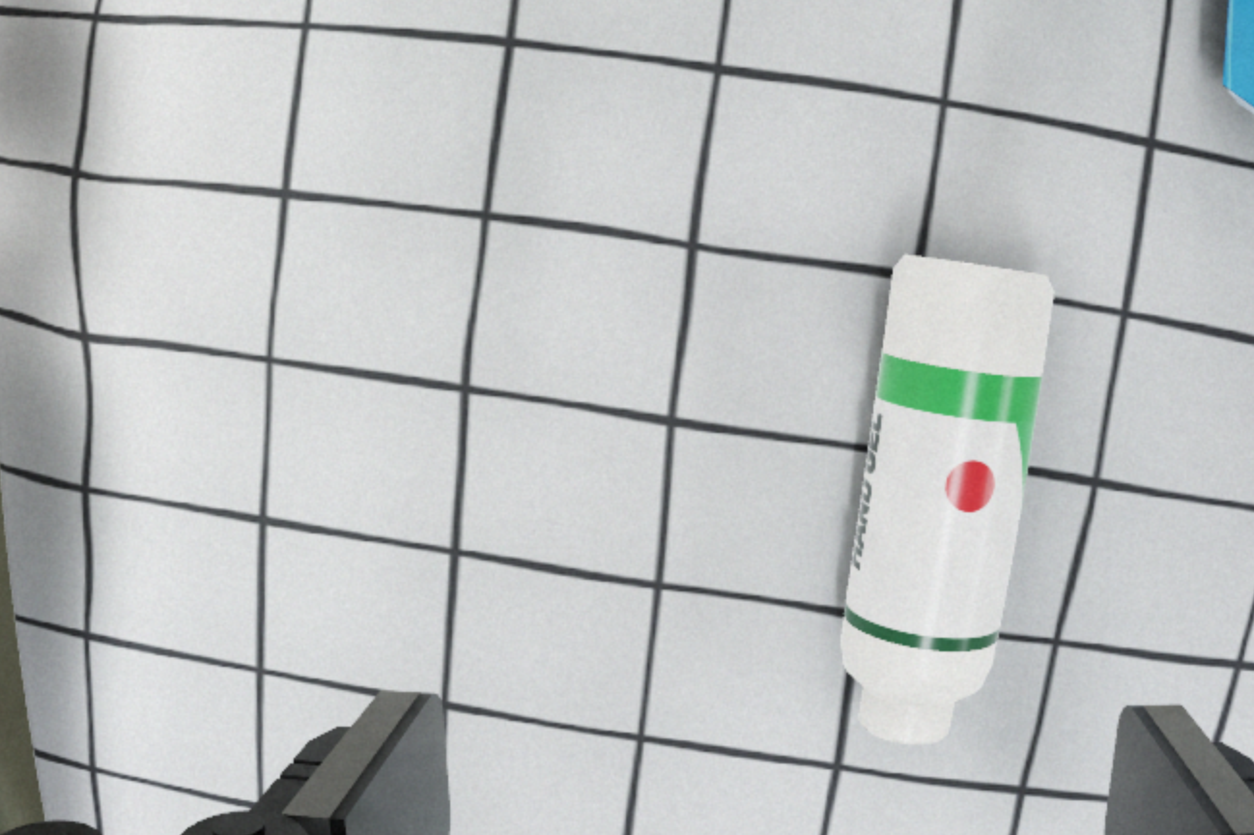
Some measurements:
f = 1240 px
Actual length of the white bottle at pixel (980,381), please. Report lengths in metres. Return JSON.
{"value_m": 0.089}
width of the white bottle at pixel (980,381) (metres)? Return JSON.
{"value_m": 0.032}
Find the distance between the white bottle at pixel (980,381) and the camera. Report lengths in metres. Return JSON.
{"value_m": 0.231}
